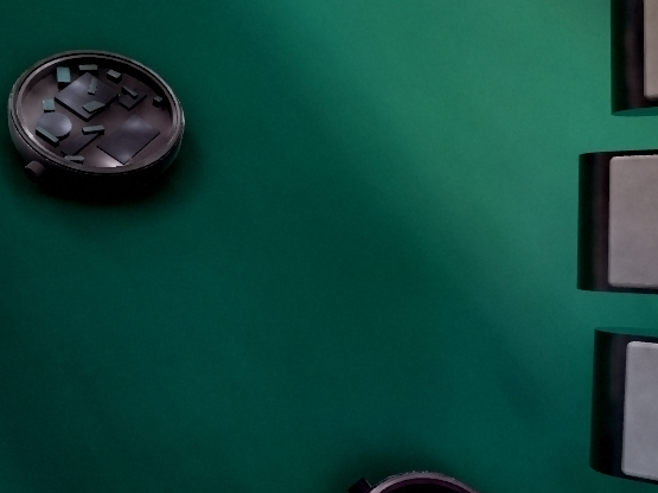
> camera to point x=12, y=475 distance pls
A. 28.9 centimetres B. 14.6 centimetres
B
> camera to point x=101, y=446 distance pls
A. 8.9 centimetres B. 15.4 centimetres C. 46.0 centimetres D. 26.6 centimetres
B
> camera to point x=199, y=43 distance pls
A. 22.3 centimetres B. 11.4 centimetres
A
> camera to point x=356, y=26 distance pls
A. 24.7 centimetres B. 12.1 centimetres
A
